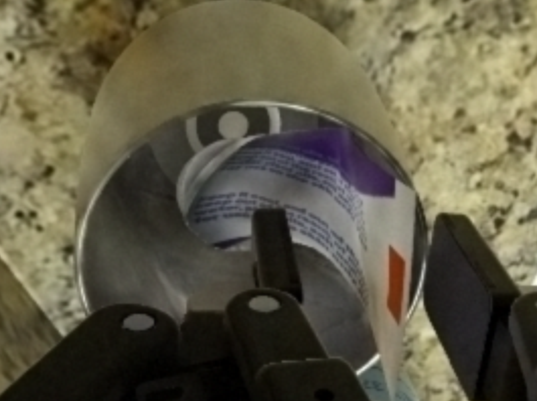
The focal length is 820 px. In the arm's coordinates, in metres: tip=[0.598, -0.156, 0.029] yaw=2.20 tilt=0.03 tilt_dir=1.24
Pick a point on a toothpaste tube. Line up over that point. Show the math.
Toothpaste tube: at (219, 197)
Going straight down, the gripper lands at: (329, 186)
Offset right in the picture ≈ -0.026 m
Offset up in the picture ≈ -0.015 m
Picture right, in the arm's axes = (cos(yaw), sin(yaw)) = (cos(2.20), sin(2.20)) = (-0.589, 0.808)
Picture up, in the arm's axes = (-sin(yaw), cos(yaw)) = (-0.808, -0.589)
Move = offset right · picture right + offset up · picture up = -0.026 · (-0.589, 0.808) + (-0.015) · (-0.808, -0.589) = (0.027, -0.012) m
Target = tip + move = (0.598, -0.156) + (0.027, -0.012) = (0.625, -0.168) m
Distance to move = √(0.027² + (-0.012)²) = 0.030 m
Already lined up (within 0.02 m)? 0.030 ≥ 0.02, so no
